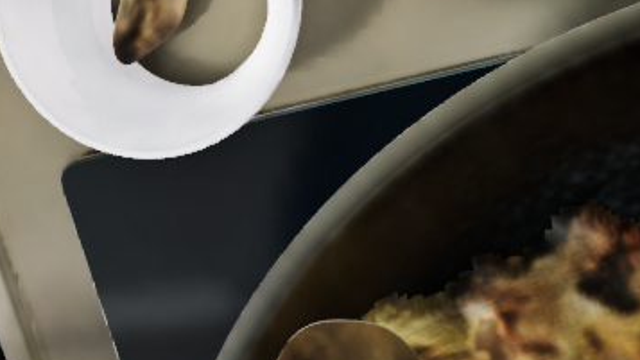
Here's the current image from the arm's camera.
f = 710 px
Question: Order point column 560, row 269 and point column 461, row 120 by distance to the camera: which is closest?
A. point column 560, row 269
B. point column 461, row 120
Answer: B

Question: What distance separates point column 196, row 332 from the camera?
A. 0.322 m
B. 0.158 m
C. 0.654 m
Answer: A

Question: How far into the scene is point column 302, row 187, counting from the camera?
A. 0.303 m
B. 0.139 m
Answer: A

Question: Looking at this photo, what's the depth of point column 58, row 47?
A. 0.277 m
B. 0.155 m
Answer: A

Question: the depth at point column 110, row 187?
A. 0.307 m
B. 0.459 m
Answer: A

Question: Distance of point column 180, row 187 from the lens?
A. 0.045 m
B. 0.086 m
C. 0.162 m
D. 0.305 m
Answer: D

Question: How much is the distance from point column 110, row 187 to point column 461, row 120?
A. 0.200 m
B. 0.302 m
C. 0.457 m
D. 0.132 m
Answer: A

